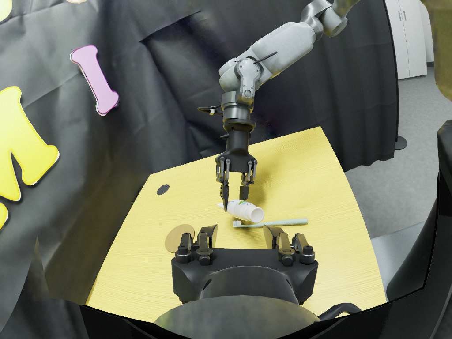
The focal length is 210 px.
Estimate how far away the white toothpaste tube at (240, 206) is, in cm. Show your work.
Real span ≈ 3.8 cm
Edge pixels: (237, 218), (243, 200)
Span in pixels = sqrt((243 - 237)^2 + (218 - 200)^2) = 19 px
Depth = focal length * real span / span in pixels = 210 * 3.8 / 19 = 42.0 cm
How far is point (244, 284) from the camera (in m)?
0.07
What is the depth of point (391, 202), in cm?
104.2
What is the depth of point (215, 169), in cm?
77.5
